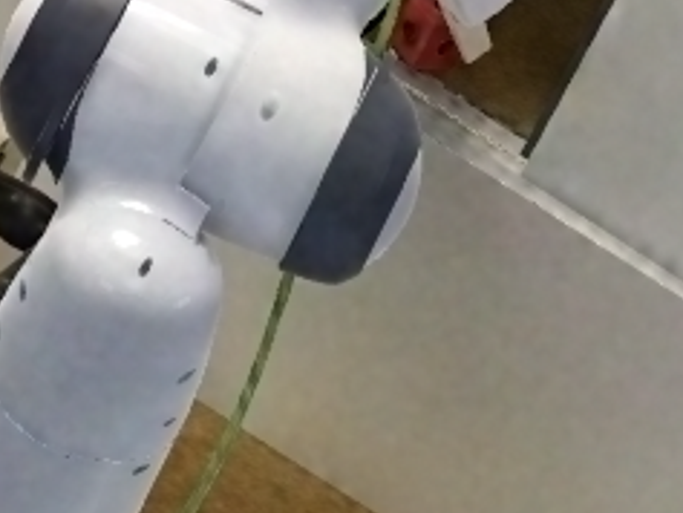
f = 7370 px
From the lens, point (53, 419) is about 11.9 feet away.
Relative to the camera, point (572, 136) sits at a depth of 13.9 feet.
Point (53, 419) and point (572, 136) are 2.2 feet apart.
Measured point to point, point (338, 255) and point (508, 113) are 2.3 feet apart.
